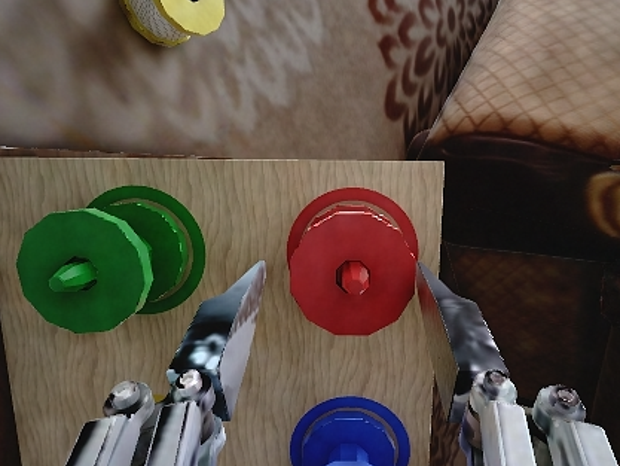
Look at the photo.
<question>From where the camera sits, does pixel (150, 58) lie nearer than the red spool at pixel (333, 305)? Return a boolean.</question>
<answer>false</answer>
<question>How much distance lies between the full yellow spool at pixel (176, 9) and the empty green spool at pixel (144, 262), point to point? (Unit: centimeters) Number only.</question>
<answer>15</answer>
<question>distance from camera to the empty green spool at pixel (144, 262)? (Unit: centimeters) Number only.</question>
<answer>14</answer>
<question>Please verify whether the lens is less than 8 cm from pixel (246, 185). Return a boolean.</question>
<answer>false</answer>
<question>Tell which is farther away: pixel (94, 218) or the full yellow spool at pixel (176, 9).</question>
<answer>full yellow spool at pixel (176, 9)</answer>
